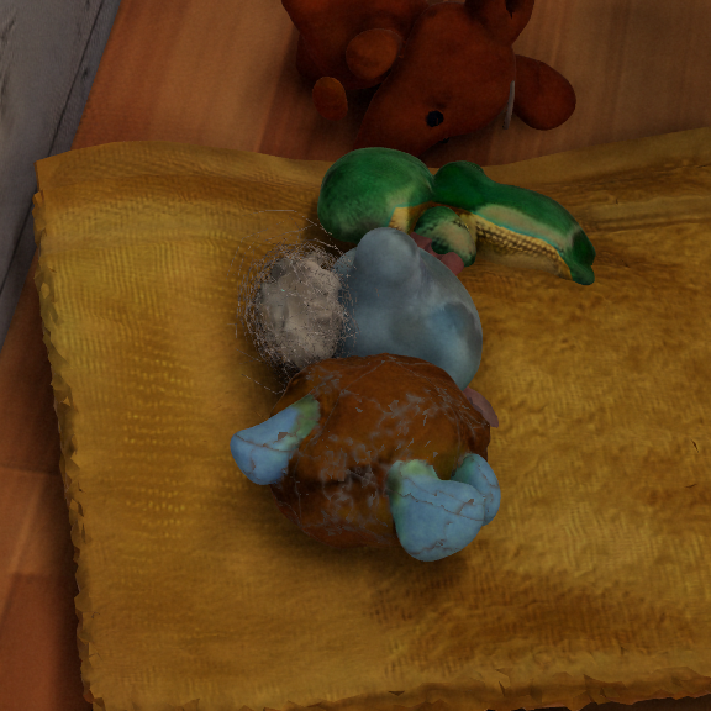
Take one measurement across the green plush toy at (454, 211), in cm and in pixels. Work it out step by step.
True size: about 6.6 cm
Edges: (320, 185), (588, 238)
Apparent size = sqrt((588 - 320)^2 + (238 - 185)^2) = 273 px
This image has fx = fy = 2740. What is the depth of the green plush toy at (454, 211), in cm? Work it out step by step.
Distance = focal length * true size / apparent size = 2740 * 6.6 / 273 = 66.2 cm
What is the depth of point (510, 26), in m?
0.702
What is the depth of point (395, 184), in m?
0.652
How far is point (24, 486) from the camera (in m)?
0.660
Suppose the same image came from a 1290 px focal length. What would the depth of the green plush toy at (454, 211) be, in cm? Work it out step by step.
Distance = focal length * true size / apparent size = 1290 * 6.6 / 273 = 31.2 cm
